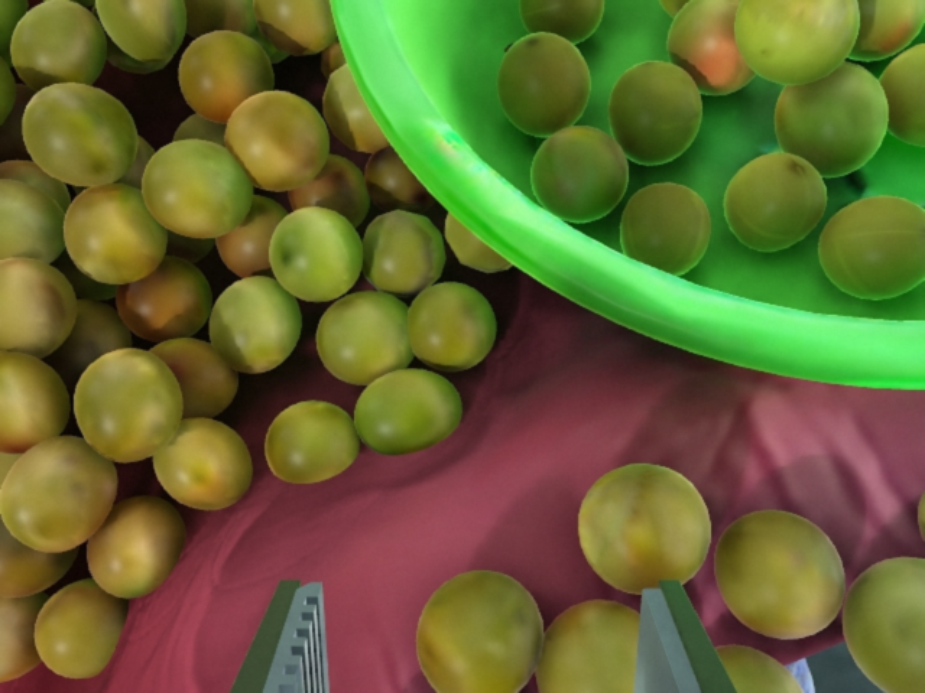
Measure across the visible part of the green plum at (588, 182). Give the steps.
True size ~ 3.1 cm
Opposite edges: (545, 140), (613, 207)
Apparent size = sqrt((613 - 545)**2 + (207 - 140)**2) = 95 px
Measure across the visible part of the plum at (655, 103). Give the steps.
True size ~ 3.3 cm
Opposite edges: (655, 60), (655, 164)
Apparent size = 164 - 60 = 104 px
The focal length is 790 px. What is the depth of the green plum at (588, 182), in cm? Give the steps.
Depth = focal length * true size / apparent size = 790 * 3.1 / 95 = 25.8 cm
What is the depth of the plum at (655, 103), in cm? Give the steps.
Depth = focal length * true size / apparent size = 790 * 3.3 / 104 = 25.1 cm
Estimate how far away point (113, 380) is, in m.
0.241
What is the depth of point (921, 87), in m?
0.249
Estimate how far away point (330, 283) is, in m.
0.270
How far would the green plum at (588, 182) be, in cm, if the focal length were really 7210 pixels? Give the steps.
Depth = focal length * true size / apparent size = 7210 * 3.1 / 95 = 235.3 cm
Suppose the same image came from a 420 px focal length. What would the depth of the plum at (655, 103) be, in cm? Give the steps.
Depth = focal length * true size / apparent size = 420 * 3.3 / 104 = 13.3 cm
